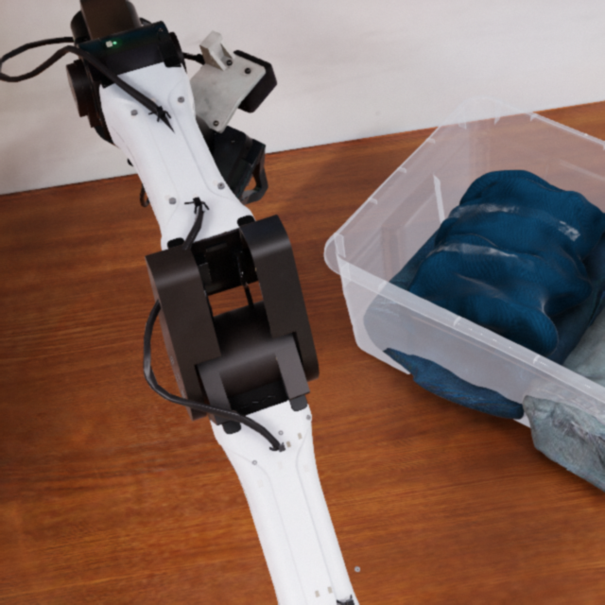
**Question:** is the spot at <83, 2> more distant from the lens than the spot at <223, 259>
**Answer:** Yes.

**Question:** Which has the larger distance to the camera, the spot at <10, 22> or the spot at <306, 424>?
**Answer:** The spot at <10, 22>.

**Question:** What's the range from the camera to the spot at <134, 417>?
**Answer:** 132.4 cm.

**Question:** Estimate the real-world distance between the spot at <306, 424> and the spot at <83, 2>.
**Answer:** 40.8 cm.

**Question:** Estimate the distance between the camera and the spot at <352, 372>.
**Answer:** 134.0 cm.

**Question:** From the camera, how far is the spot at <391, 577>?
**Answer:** 118.8 cm.

